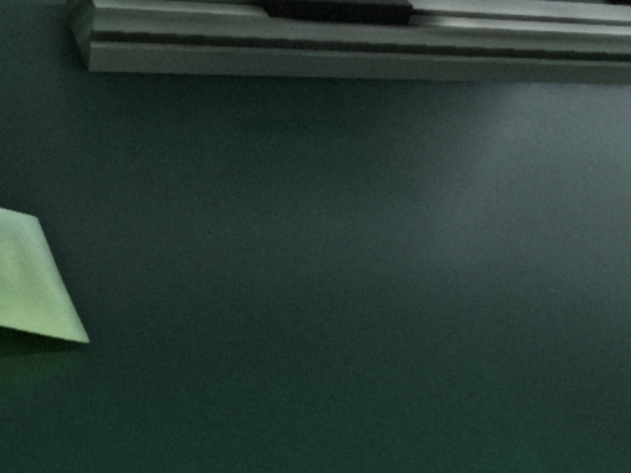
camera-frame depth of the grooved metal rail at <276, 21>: 45 centimeters
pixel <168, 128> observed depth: 40 centimeters
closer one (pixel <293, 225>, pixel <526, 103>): pixel <293, 225>
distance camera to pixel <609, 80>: 55 centimeters
